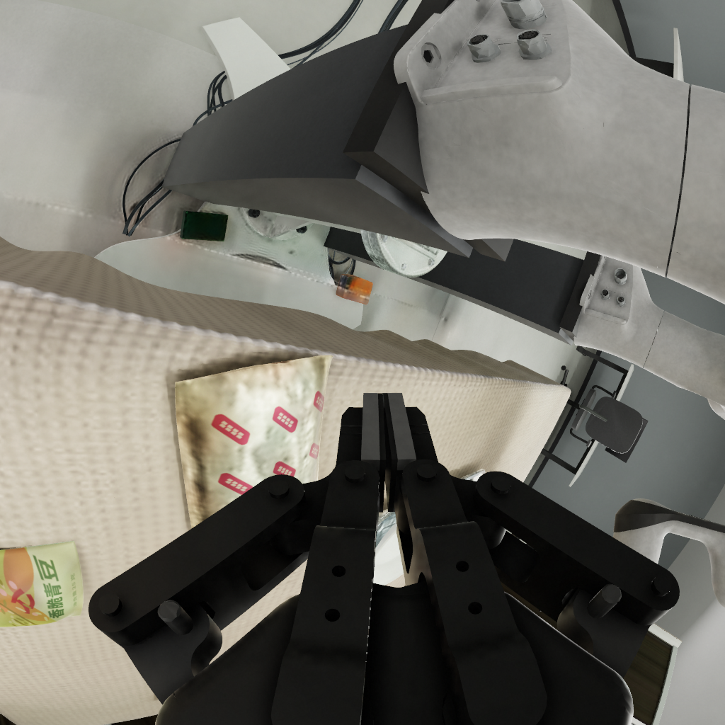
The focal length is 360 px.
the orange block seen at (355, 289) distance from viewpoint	111.8 centimetres
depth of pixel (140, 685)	24.0 centimetres
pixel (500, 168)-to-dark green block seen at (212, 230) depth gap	60.6 centimetres
